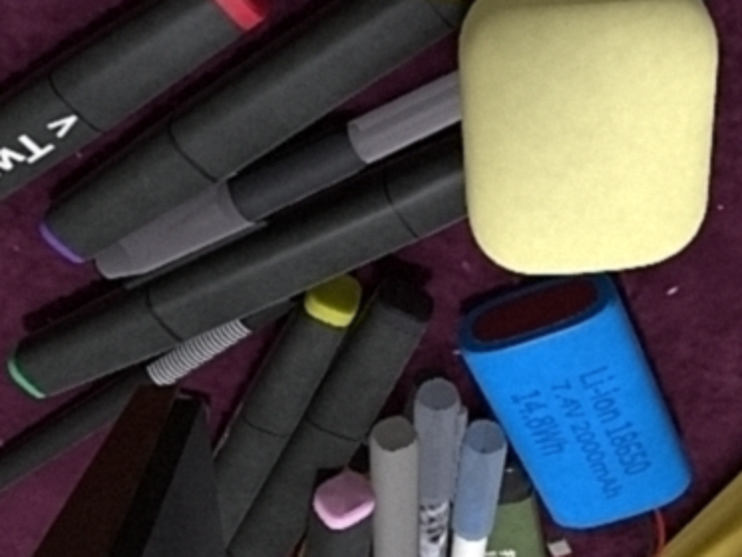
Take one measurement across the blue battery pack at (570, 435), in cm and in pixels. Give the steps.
Real size ≈ 3.7 cm
Edge pixels: (519, 458), (662, 396)
Size in pixels = √((662 − 519)² + (458 − 396)²) = 156 px
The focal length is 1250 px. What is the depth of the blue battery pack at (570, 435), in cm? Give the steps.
Distance from the camera = focal length × real size ÷ size in pixels = 1250 × 3.7 ÷ 156 = 29.6 cm
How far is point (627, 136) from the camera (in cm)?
22.1
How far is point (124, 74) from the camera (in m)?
0.233
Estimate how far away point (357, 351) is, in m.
0.277
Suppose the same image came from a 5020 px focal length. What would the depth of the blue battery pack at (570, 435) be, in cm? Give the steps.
Distance from the camera = focal length × real size ÷ size in pixels = 5020 × 3.7 ÷ 156 = 119.1 cm
